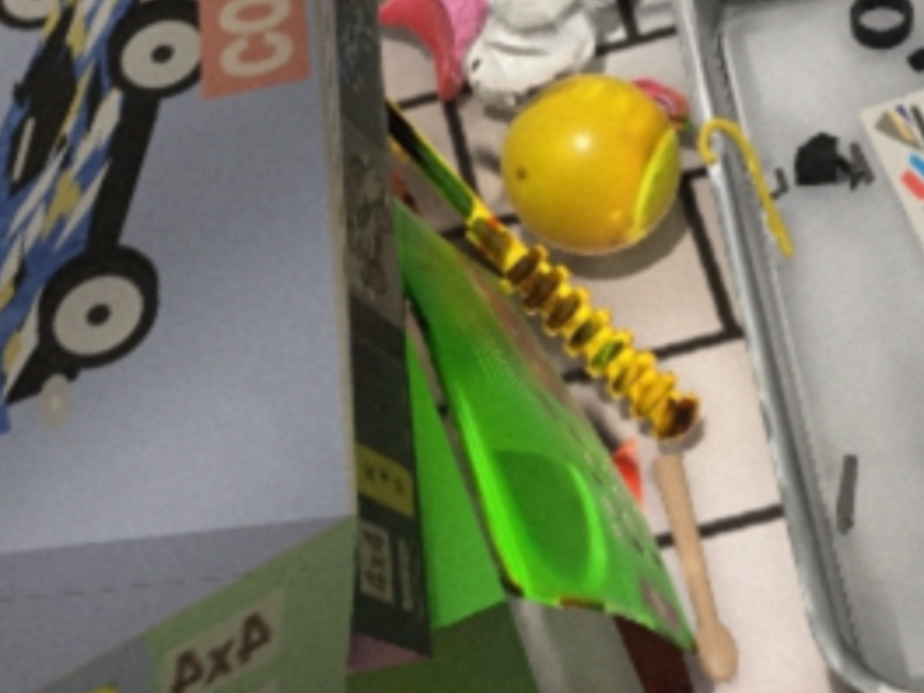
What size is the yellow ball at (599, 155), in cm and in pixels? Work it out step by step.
Actual span: about 6.0 cm
Opposite edges: (528, 227), (654, 101)
Span in pixels = sqrt((654 - 528)^2 + (227 - 101)^2) = 178 px
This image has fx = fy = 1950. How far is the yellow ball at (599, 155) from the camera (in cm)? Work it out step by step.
Depth = focal length * actual span / span in pixels = 1950 * 6.0 / 178 = 65.7 cm
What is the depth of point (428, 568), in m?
0.502
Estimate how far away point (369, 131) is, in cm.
57.7
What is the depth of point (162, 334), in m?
0.460
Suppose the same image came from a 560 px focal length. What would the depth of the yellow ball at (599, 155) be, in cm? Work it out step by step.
Depth = focal length * actual span / span in pixels = 560 * 6.0 / 178 = 18.9 cm
